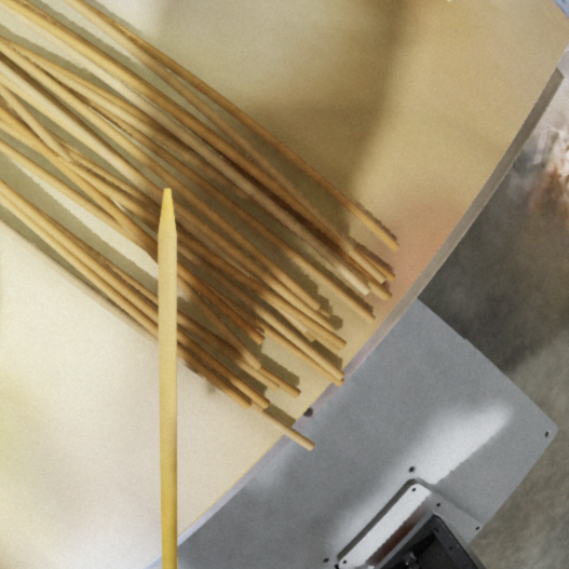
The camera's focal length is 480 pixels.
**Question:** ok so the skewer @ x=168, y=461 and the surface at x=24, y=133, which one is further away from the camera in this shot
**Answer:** surface at x=24, y=133

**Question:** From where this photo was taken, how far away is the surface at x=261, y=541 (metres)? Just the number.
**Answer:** 0.61

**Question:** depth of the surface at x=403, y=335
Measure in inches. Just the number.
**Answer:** 23

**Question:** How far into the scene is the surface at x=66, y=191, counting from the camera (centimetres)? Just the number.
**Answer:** 16

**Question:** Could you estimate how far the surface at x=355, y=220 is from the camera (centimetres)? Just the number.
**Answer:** 19

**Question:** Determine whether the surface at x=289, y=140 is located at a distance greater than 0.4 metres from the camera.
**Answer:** no

